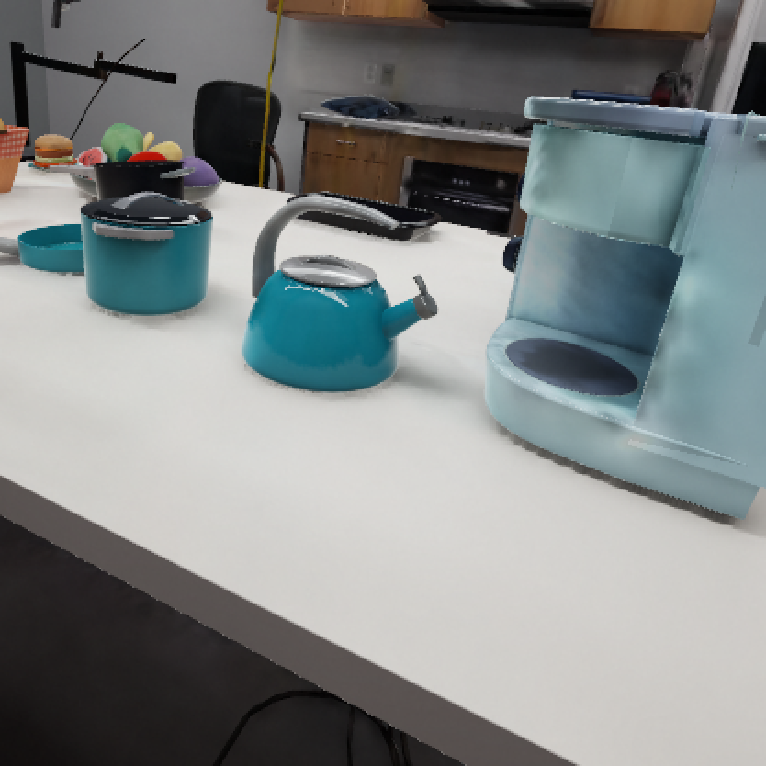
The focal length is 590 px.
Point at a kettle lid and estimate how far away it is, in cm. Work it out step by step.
Pixel: (311, 270)
Endpoints: (281, 271), (374, 271)
Apparent size = 374 - 281 = 93 px
True size ≈ 7.2 cm
Distance = focal length * true size / apparent size = 590 * 7.2 / 93 = 45.7 cm
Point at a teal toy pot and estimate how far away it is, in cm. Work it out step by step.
Pixel: (120, 280)
Endpoints: (84, 263), (209, 267)
Apparent size = sqrt((209 - 84)^2 + (267 - 263)^2) = 125 px
True size ≈ 10.4 cm
Distance = focal length * true size / apparent size = 590 * 10.4 / 125 = 49.1 cm
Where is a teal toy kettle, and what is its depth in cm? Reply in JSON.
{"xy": [292, 329], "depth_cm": 41.0}
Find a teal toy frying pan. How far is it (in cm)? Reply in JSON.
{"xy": [48, 250], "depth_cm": 58.4}
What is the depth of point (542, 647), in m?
0.236
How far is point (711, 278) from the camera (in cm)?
29.5
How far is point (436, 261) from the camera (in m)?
0.811
